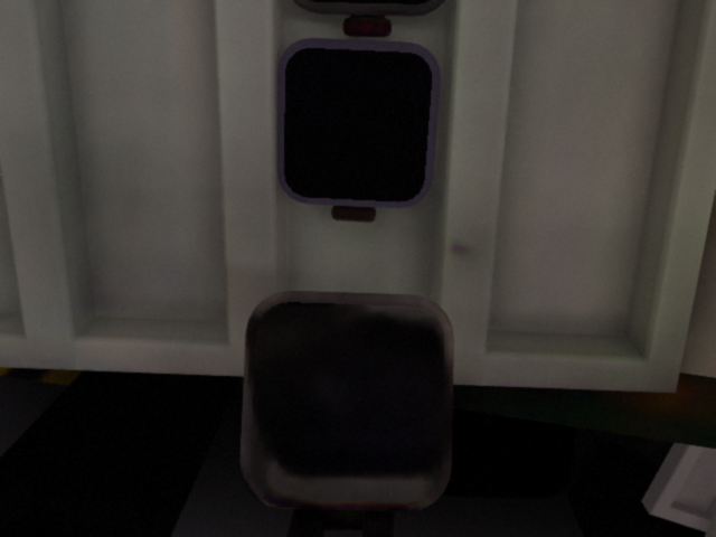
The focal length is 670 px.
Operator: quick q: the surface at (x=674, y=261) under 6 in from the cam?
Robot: no
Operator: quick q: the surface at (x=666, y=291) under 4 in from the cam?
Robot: no
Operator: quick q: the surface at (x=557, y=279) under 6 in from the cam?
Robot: no
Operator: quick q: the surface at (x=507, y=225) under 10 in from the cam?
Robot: yes
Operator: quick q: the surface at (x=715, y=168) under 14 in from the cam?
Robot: yes
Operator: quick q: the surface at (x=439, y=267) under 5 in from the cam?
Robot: no
